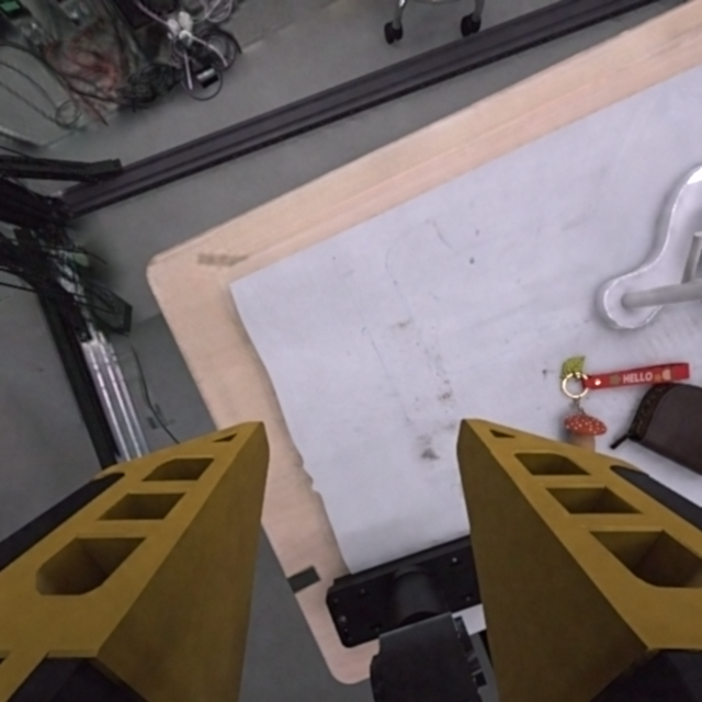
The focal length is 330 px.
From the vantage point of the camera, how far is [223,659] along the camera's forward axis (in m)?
0.061

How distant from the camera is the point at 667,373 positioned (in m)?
0.362

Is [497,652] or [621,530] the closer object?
[621,530]

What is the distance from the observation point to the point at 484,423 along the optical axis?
85mm

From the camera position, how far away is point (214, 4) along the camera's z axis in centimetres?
97.9

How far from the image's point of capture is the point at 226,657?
62 millimetres

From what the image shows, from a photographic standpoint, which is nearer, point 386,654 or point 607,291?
point 386,654

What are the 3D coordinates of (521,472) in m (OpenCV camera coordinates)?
(0.032, 0.023, 0.062)

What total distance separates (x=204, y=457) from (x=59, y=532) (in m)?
0.025

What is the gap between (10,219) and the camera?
923mm

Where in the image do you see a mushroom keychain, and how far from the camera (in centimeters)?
(581,427), 35.2 centimeters

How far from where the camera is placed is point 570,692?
0.043 m

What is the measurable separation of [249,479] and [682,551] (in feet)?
0.254

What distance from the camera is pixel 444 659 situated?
24.9 centimetres

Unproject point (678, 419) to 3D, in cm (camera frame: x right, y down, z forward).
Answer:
(35.5, 7.4, 35.6)

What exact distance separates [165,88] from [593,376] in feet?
4.299

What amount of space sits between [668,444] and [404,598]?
0.329 metres

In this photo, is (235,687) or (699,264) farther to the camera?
(699,264)
